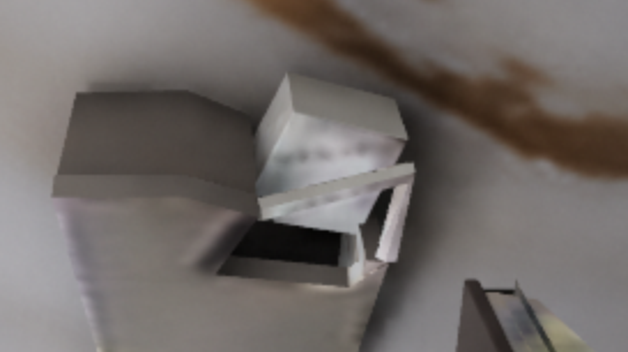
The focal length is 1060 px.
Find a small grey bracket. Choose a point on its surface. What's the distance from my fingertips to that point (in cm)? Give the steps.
Where the fingertips would meet: pixel (221, 324), depth: about 13.0 cm
Small grey bracket: pixel (171, 293), depth: about 16.9 cm
Forward = object depth - fingertip depth = 16.9 - 13.0 = 3.9 cm
Right of the fingertips: about -0.7 cm
Down from the fingertips: about -0.1 cm
Total distance = sqrt(forward^2 + right^2 + down^2) = sqrt(3.9^2 + (-0.7)^2 + (-0.1)^2) = 4.0 cm
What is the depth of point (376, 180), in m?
0.15
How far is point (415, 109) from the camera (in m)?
0.17
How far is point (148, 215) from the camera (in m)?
0.15
